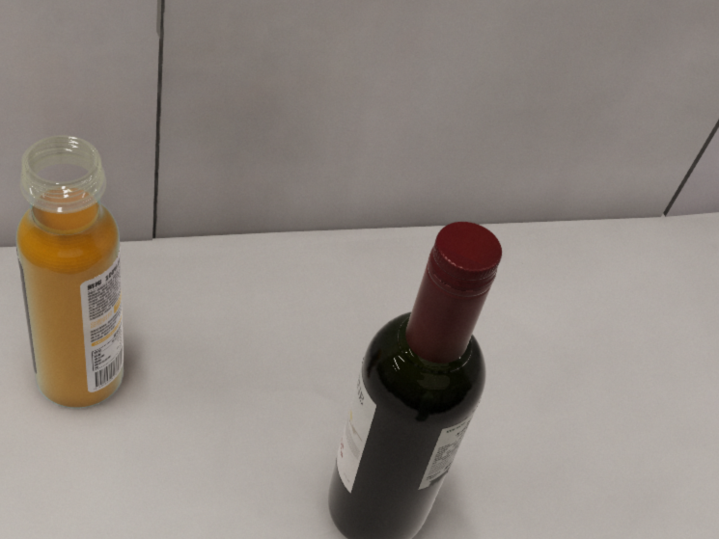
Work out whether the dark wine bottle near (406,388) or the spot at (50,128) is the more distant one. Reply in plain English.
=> The spot at (50,128) is further.
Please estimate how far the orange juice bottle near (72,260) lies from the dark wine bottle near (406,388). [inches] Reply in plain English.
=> roughly 7.3 inches
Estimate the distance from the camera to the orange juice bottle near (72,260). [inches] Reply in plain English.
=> About 20.4 inches.
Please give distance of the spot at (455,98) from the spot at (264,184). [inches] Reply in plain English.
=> The distance is about 5.6 inches.
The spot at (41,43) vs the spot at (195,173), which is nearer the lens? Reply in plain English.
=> The spot at (41,43) sits closer.
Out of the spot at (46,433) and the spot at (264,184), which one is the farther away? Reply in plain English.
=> Looks like the spot at (264,184).
